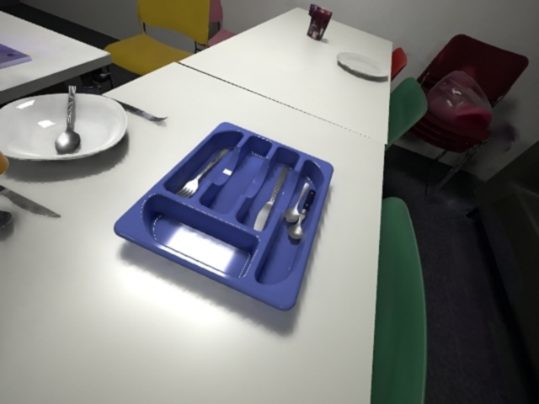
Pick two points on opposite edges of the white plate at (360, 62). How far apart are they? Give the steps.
True span ≈ 25.7 cm
Endpoints: (336, 56), (388, 74)
Span in pixels = √((388 − 336)² + (74 − 56)²) = 55 px
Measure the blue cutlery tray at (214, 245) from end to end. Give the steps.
True span ≈ 27.9 cm
Endpoints: (166, 174), (313, 240)
Span in pixels = √((313 − 166)² + (240 − 174)²) = 161 px
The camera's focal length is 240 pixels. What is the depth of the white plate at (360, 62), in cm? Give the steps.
Depth = focal length × true span / span in pixels = 240 × 25.7 / 55 = 112.1 cm
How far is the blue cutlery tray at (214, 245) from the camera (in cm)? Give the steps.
Depth = focal length × true span / span in pixels = 240 × 27.9 / 161 = 41.6 cm
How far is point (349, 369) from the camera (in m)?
0.32
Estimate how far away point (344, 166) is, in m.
0.61
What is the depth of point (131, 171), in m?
0.46
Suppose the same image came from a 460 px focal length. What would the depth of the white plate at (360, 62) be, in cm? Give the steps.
Depth = focal length × true span / span in pixels = 460 × 25.7 / 55 = 214.9 cm
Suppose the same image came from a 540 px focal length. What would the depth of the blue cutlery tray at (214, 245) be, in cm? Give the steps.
Depth = focal length × true span / span in pixels = 540 × 27.9 / 161 = 93.6 cm
